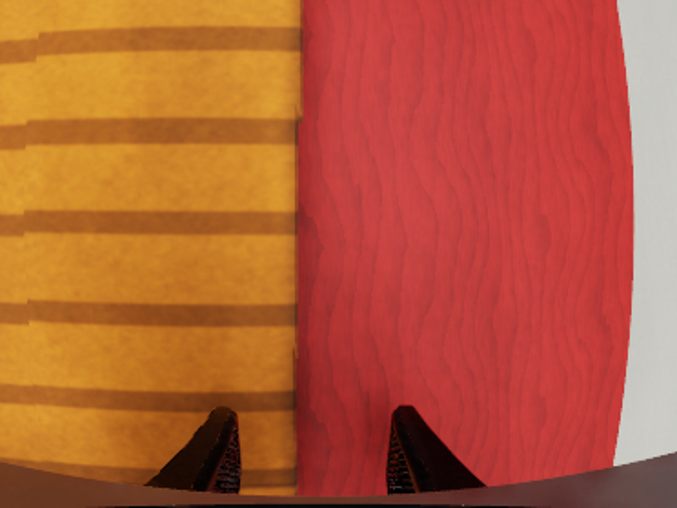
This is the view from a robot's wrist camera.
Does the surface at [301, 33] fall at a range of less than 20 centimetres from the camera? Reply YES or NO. YES
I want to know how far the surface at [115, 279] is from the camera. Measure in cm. 13.9
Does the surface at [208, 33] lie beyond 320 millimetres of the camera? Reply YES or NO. NO
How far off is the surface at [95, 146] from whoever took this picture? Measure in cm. 13.5
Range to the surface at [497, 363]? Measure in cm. 16.8
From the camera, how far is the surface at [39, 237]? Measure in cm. 13.4
